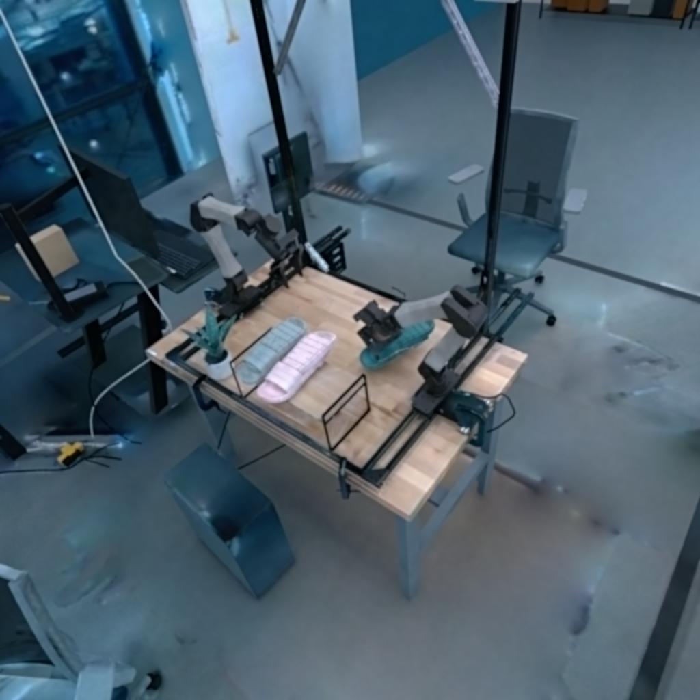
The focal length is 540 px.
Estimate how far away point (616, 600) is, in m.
2.086
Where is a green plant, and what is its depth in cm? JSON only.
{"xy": [221, 355], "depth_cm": 194.1}
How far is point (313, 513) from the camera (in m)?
2.489
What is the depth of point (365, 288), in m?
2.270
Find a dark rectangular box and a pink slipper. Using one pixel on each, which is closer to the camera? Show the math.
Dark rectangular box: at (260, 540), depth ≈ 205.5 cm
Pink slipper: at (268, 394), depth ≈ 167.1 cm
Comparison: 167.1 < 205.5
Closer to the camera: pink slipper
